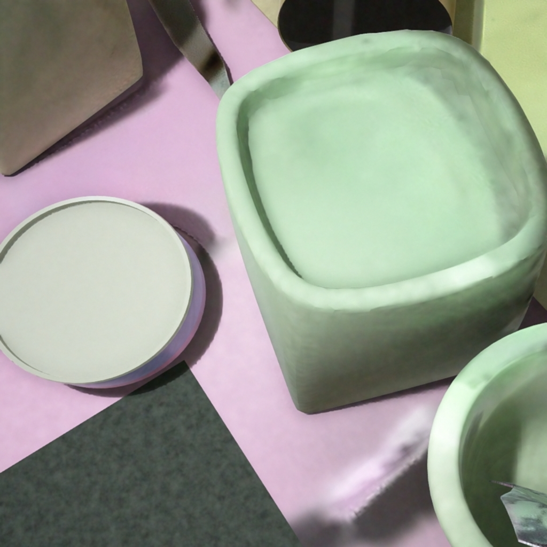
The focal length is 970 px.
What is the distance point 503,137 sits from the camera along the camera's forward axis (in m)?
0.274

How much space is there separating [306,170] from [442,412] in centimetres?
7.9

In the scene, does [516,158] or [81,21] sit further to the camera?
[81,21]

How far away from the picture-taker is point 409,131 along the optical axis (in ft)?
0.931

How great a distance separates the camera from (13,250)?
34.9 centimetres

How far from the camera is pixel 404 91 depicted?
29.0cm

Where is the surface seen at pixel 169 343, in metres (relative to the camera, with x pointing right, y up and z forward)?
(-0.036, -0.024, 0.331)

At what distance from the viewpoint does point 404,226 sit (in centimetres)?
27.1

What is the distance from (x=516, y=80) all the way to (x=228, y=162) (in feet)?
0.549

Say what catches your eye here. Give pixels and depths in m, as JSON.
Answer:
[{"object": "round tin", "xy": [120, 322], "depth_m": 0.334}, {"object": "pale green container", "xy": [327, 193], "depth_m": 0.277}, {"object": "kitchen knife", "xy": [188, 44], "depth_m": 0.403}]

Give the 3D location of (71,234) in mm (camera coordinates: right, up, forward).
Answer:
(-73, 14, 350)

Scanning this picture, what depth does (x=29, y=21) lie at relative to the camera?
0.329m

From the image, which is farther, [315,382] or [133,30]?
[133,30]

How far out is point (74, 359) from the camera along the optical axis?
1.081 feet

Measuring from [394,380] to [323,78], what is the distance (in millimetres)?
102

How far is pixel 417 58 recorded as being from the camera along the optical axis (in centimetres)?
28.8

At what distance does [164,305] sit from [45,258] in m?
0.048
